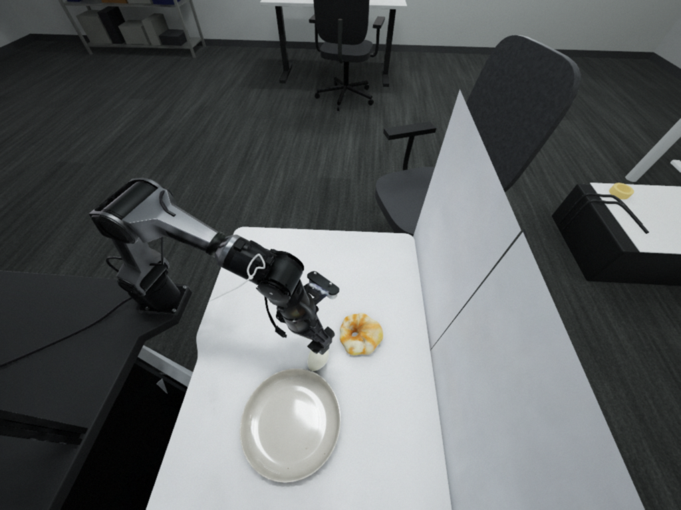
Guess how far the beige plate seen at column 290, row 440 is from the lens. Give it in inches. roughly 24.0 in
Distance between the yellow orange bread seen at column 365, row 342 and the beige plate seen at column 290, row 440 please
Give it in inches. roughly 10.2 in
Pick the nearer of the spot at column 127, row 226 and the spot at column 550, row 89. the spot at column 127, row 226
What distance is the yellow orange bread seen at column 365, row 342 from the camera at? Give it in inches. roughly 27.8 in
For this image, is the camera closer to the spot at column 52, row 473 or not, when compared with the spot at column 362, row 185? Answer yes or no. yes
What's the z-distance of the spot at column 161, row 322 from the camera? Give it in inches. roughly 29.6 in
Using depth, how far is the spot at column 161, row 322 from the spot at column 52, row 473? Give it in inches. roughly 12.8 in
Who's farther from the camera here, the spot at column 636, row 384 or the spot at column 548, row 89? the spot at column 636, row 384
